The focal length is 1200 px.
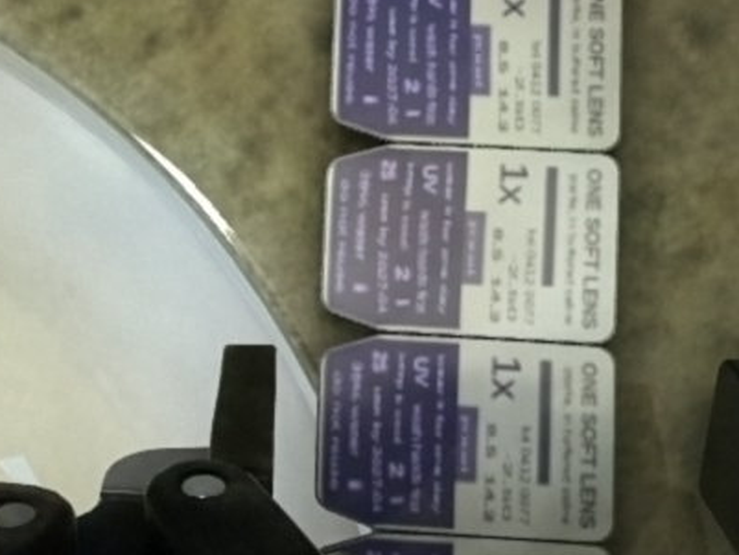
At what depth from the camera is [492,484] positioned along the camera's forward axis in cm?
18.0

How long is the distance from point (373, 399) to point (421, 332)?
1.2cm

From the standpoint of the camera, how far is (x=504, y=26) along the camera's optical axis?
18.9 cm

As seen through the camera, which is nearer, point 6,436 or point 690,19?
point 690,19

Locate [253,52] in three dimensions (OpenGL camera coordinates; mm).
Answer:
(-19, 36, -194)

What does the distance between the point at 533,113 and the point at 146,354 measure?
0.366 feet

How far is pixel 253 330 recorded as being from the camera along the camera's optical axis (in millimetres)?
219

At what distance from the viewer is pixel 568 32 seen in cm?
18.9

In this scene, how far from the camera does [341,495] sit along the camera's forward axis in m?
0.178

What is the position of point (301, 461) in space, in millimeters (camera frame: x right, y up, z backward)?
(-13, -35, -224)

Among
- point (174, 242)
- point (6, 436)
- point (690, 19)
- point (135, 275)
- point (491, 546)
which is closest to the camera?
point (491, 546)

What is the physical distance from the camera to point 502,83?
0.188 meters

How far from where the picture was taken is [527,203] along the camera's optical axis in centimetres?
18.6

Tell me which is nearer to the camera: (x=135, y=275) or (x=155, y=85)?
(x=155, y=85)

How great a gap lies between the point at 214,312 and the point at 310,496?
0.040 metres

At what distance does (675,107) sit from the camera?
0.656 ft

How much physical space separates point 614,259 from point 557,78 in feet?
0.095
